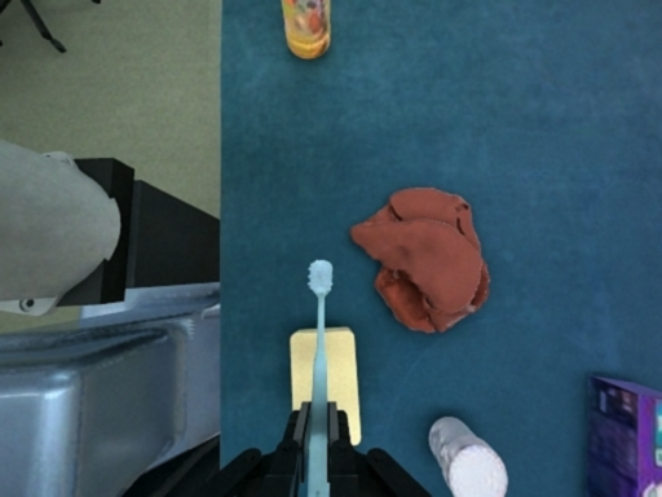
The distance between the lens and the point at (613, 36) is 0.308 meters.
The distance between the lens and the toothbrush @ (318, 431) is 0.144 meters.
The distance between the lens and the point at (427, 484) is 0.230 meters.
